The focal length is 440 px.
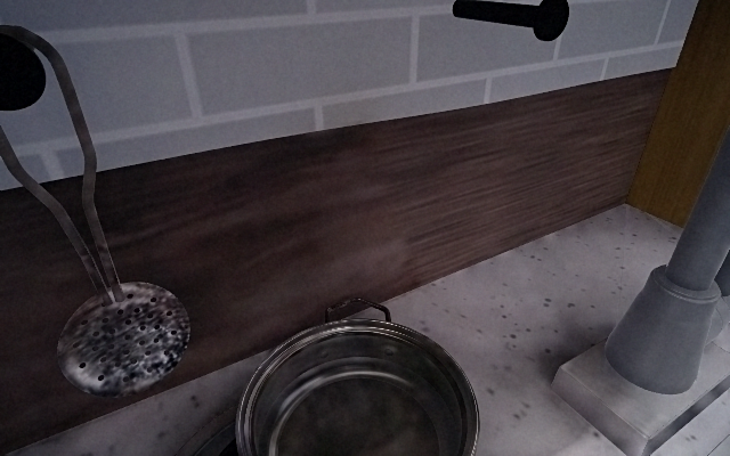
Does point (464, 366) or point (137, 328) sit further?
point (464, 366)

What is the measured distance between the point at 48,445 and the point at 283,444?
126mm

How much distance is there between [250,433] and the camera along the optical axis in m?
0.175

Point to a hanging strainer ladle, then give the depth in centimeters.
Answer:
(114,301), 17.4 centimeters

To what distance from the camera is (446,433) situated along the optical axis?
7.91 inches

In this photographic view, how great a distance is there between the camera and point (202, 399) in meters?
0.243

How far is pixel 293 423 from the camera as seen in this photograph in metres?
0.207

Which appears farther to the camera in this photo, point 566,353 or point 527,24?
point 566,353

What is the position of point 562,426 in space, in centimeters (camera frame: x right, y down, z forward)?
(10.3, 10.4, 22.7)

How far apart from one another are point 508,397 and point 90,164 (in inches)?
8.97

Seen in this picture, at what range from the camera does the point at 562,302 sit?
0.309 m

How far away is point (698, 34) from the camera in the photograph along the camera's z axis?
1.123 ft

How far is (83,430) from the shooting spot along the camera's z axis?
0.228 m

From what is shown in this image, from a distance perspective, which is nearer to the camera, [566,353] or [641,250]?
[566,353]

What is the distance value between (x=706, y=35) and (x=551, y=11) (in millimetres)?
252

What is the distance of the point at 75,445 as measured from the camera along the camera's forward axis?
22.1cm

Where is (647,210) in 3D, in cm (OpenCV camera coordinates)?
(26.9, -1.7, 41.5)
